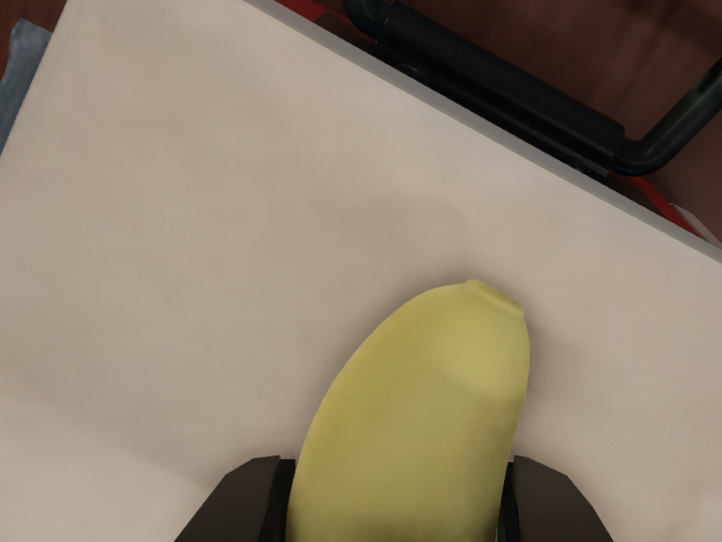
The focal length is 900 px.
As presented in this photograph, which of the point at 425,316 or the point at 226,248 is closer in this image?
the point at 425,316

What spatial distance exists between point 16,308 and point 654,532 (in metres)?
0.123

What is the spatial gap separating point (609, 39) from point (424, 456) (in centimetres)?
15.3

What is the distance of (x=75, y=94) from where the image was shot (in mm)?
145

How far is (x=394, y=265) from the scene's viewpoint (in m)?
0.151

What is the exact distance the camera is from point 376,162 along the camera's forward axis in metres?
0.146

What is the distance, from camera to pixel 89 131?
5.79 inches

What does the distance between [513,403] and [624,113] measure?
0.139 meters

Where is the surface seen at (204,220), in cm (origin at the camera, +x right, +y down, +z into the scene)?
(-2.6, -0.8, 15.1)

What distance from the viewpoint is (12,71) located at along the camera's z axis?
9.73 inches

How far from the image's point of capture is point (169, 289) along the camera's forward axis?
6.10 inches

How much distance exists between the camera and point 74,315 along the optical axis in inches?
6.21

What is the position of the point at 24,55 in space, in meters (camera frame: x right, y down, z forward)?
(-0.090, -0.058, 0.245)

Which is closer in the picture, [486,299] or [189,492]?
[486,299]

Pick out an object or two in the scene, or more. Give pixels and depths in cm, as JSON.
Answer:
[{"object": "yellow banana", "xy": [403, 422], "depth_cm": 12.4}]

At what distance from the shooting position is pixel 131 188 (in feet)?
0.491

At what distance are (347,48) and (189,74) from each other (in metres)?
0.025
